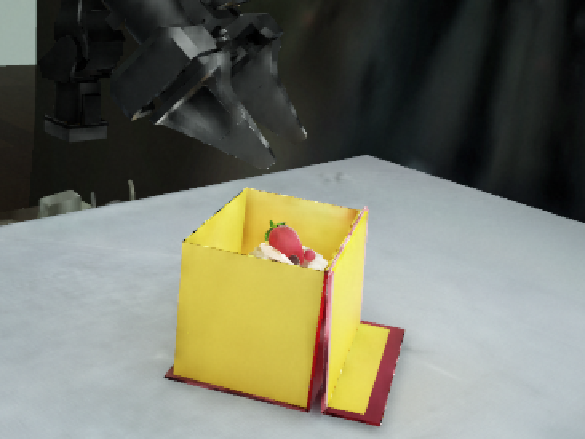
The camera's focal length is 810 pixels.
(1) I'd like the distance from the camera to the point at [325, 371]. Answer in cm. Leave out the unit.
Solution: 50.7
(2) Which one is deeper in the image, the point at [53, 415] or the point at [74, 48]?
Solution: point at [74, 48]
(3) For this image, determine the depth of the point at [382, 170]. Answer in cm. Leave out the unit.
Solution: 110.0
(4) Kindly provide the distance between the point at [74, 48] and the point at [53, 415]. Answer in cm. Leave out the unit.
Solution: 63.6
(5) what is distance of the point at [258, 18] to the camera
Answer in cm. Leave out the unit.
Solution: 58.4
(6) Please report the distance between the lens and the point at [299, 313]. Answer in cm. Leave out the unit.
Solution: 50.2
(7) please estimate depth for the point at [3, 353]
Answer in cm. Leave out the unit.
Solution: 54.5
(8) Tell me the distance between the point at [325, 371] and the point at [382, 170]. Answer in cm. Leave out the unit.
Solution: 62.3
